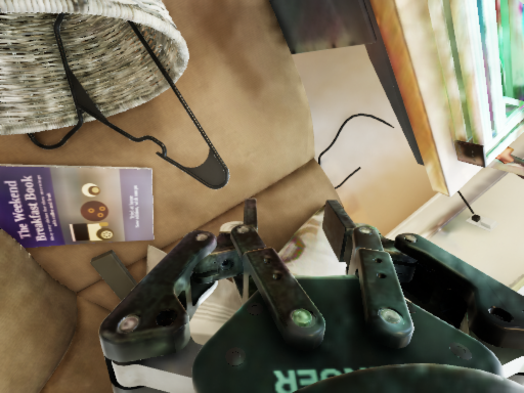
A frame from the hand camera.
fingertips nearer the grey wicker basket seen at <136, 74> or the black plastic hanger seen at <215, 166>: the black plastic hanger
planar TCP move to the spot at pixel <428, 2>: right 160 millimeters, then up 153 millimeters
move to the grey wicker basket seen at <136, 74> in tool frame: left 184 millimeters, then up 89 millimeters, then forward 278 millimeters
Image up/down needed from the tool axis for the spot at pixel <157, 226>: down
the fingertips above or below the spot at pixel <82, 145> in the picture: below
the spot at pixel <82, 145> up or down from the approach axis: down
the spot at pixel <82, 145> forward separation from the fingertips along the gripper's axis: 290 millimeters
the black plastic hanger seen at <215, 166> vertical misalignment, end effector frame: down 34 millimeters
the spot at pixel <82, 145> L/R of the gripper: left
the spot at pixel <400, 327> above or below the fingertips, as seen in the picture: below
